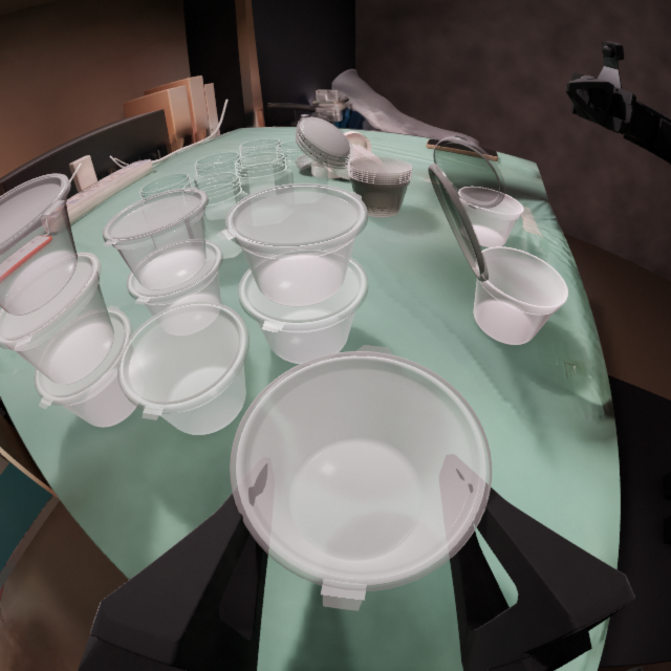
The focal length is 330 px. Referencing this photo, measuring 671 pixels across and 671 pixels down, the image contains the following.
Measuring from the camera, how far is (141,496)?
137 millimetres

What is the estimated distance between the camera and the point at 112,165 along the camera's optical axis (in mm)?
560

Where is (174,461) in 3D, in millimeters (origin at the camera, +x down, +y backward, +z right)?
(67, -153, -86)

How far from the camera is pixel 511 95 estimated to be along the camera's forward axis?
1.24 m

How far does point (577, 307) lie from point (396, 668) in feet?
0.96

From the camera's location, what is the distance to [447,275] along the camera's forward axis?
0.27 metres

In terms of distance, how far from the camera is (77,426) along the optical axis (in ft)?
0.53

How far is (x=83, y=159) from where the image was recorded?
41.0cm

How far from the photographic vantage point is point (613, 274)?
1304 mm

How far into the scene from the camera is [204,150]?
0.64 m

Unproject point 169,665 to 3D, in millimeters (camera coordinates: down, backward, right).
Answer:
(53, -29, -27)

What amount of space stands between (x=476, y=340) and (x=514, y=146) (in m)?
1.82

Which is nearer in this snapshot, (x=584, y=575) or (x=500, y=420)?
(x=584, y=575)

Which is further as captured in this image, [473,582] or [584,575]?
[473,582]

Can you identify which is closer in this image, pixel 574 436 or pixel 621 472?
pixel 574 436

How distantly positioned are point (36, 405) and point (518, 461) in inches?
12.70

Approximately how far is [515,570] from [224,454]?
0.14 metres
